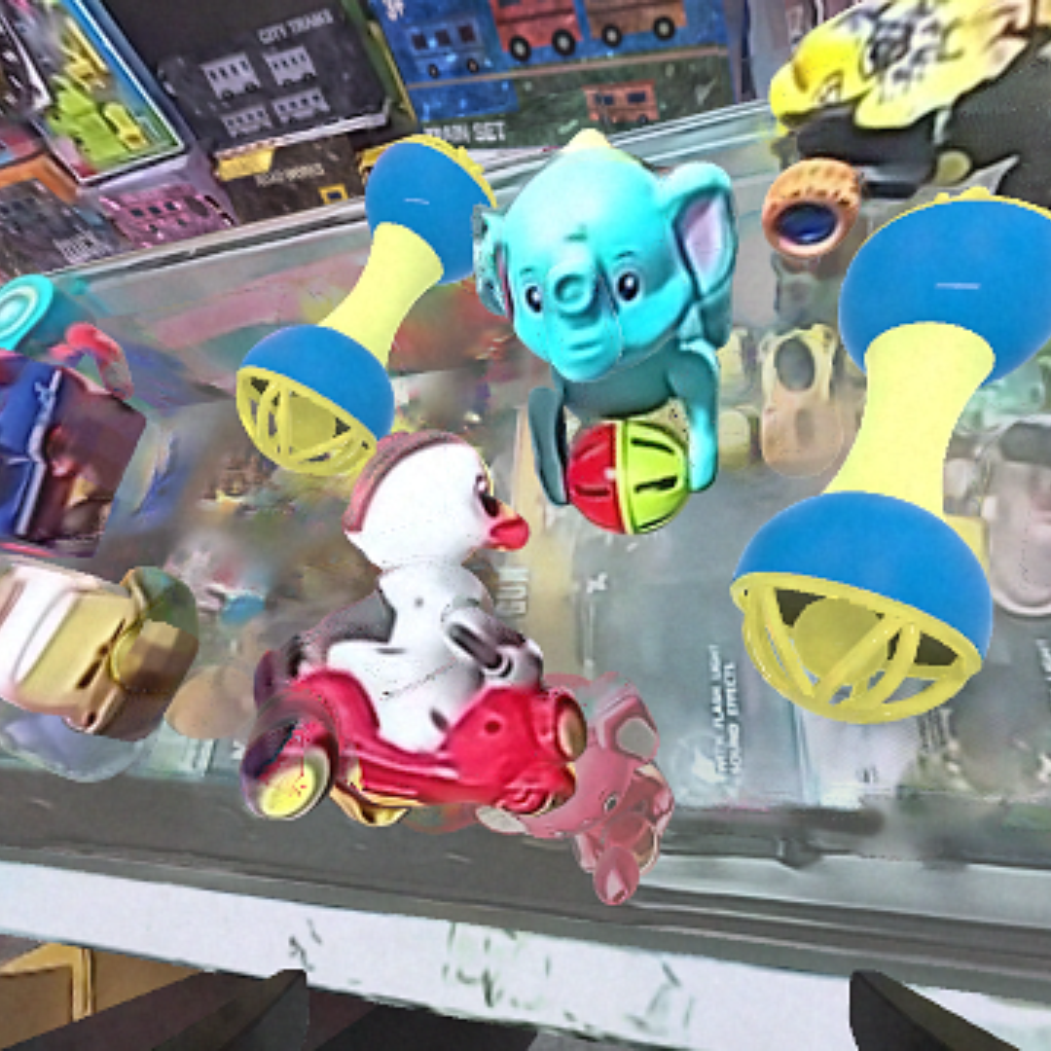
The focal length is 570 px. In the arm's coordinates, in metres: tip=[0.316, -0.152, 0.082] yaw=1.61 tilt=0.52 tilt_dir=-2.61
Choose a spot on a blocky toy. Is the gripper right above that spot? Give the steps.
Blocky toy: pixel (115, 649)
Spot straight below the gripper: (646, 884)
Gap right in the picture ≈ -0.192 m
Gap up in the picture ≈ 0.074 m
Picture right, in the arm's axes = (cos(yaw), sin(yaw)) = (cos(1.61), sin(1.61)) = (-0.039, 0.999)
Picture up, in the arm's axes = (-sin(yaw), cos(yaw)) = (-0.999, -0.039)
Move = gap right · picture right + gap up · picture up = -0.192 · (-0.039, 0.999) + 0.074 · (-0.999, -0.039) = (-0.066, -0.195) m
Target = tip + move = (0.316, -0.152) + (-0.066, -0.195) = (0.250, -0.347) m
Distance to move = √((-0.066)² + (-0.195)²) = 0.206 m
Lined up (within 0.02 m)? 0.206 ≥ 0.02, so no
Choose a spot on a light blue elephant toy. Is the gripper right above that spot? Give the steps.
Light blue elephant toy: pixel (617, 281)
Spot straight below the gripper: (646, 884)
Gap right in the picture ≈ 0.014 m, ignoring height (the point only appears left of the landing spot because of the viewpoint)
Gap up in the picture ≈ 0.135 m
Picture right, in the arm's axes = (cos(yaw), sin(yaw)) = (cos(1.61), sin(1.61)) = (-0.039, 0.999)
Picture up, in the arm's axes = (-sin(yaw), cos(yaw)) = (-0.999, -0.039)
Move = gap right · picture right + gap up · picture up = 0.014 · (-0.039, 0.999) + 0.135 · (-0.999, -0.039) = (-0.135, 0.009) m
Target = tip + move = (0.316, -0.152) + (-0.135, 0.009) = (0.181, -0.143) m
Distance to move = √((-0.135)² + 0.009²) = 0.135 m
Lined up (within 0.02 m)? 0.135 ≥ 0.02, so no
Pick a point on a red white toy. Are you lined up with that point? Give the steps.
Red white toy: pixel (436, 672)
Spot straight below the gripper: (646, 884)
Gap right in the picture ≈ -0.056 m
Gap up in the picture ≈ 0.060 m
Picture right, in the arm's axes = (cos(yaw), sin(yaw)) = (cos(1.61), sin(1.61)) = (-0.039, 0.999)
Picture up, in the arm's axes = (-sin(yaw), cos(yaw)) = (-0.999, -0.039)
Move = gap right · picture right + gap up · picture up = -0.056 · (-0.039, 0.999) + 0.060 · (-0.999, -0.039) = (-0.058, -0.058) m
Target = tip + move = (0.316, -0.152) + (-0.058, -0.058) = (0.258, -0.210) m
Distance to move = √((-0.058)² + (-0.058)²) = 0.082 m
Lined up (within 0.02 m)? 0.082 ≥ 0.02, so no
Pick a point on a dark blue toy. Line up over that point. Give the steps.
Dark blue toy: pixel (42, 418)
Spot straight below the gripper: (646, 884)
Gap right in the picture ≈ -0.266 m
Gap up in the picture ≈ 0.183 m
Picture right, in the arm's axes = (cos(yaw), sin(yaw)) = (cos(1.61), sin(1.61)) = (-0.039, 0.999)
Picture up, in the arm's axes = (-sin(yaw), cos(yaw)) = (-0.999, -0.039)
Move = gap right · picture right + gap up · picture up = -0.266 · (-0.039, 0.999) + 0.183 · (-0.999, -0.039) = (-0.172, -0.273) m
Target = tip + move = (0.316, -0.152) + (-0.172, -0.273) = (0.144, -0.425) m
Distance to move = √((-0.172)² + (-0.273)²) = 0.323 m
Lined up already (within 0.02 m)? 0.323 ≥ 0.02, so no
